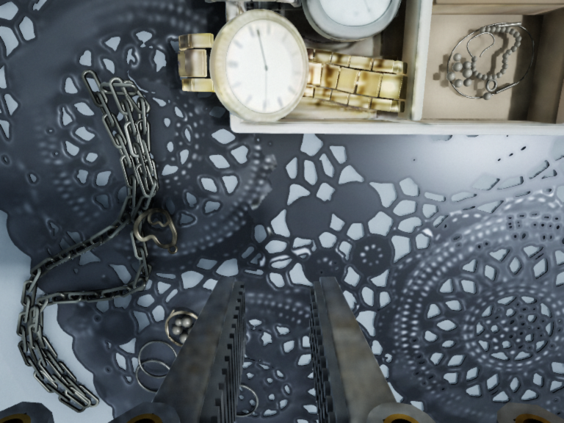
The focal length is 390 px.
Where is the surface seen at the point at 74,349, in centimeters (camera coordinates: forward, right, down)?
(20.5, -11.0, 7.3)

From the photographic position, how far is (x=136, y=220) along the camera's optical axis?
17.7cm

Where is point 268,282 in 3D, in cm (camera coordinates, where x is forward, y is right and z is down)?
(18.7, -0.7, 3.4)

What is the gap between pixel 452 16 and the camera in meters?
0.146

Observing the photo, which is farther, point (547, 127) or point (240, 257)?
point (240, 257)

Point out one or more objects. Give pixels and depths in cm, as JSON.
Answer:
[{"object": "open heart jewelry", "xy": [171, 225], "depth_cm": 18.0}, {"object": "gold watch", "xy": [276, 80], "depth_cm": 13.2}, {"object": "link chain", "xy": [148, 163], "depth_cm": 17.0}, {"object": "hoop earring", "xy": [181, 322], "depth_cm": 19.1}, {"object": "dark grey lace mat", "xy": [37, 56], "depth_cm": 16.4}]

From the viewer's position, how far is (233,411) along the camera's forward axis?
9.3 centimetres

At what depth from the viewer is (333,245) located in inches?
7.13

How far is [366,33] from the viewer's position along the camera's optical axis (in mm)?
137

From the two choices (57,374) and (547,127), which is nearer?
(547,127)

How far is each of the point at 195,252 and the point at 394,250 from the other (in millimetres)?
93

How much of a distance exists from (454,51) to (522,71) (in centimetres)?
2.7

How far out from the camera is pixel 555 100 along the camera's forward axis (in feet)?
0.450

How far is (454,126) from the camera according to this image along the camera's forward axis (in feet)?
0.442

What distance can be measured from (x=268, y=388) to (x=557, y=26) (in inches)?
7.92

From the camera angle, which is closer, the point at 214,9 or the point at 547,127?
the point at 547,127

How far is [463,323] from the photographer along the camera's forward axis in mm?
187

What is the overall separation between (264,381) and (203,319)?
12.4 centimetres
